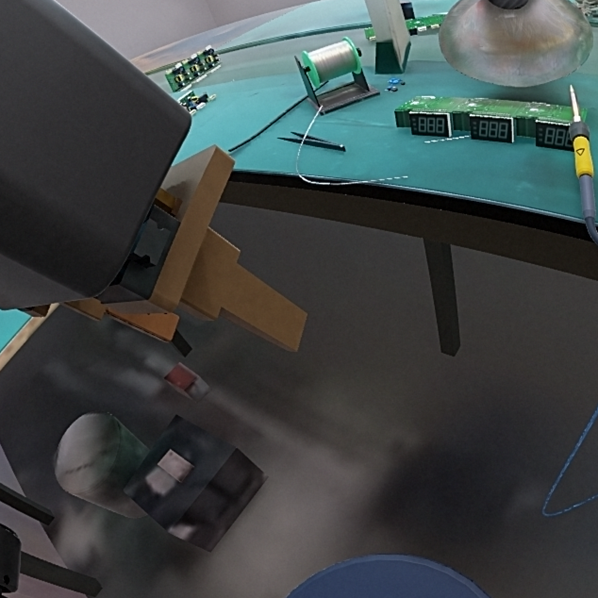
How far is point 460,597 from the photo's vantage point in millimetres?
366

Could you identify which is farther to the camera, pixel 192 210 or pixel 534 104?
pixel 534 104

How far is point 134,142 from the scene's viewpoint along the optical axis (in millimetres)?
70

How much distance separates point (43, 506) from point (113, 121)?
151.5cm

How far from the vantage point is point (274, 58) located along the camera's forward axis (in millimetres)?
1024

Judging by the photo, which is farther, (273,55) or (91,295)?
(273,55)

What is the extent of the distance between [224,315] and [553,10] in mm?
506

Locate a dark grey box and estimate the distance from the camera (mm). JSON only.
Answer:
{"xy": [216, 482], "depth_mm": 889}

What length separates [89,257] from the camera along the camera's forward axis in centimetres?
6.6

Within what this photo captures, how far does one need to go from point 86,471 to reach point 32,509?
1.386ft

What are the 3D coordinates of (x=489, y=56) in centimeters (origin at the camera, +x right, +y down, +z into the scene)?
(22.9, -30.2, 43.9)

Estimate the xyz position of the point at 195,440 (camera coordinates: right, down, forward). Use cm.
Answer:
(-24.6, 33.0, 96.2)

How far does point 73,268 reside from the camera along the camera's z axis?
2.59 inches

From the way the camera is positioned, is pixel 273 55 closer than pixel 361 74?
No

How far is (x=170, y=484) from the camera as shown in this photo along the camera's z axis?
35.33 inches

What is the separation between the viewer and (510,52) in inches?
16.93

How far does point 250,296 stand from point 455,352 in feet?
3.46

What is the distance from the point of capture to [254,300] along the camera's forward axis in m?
0.12
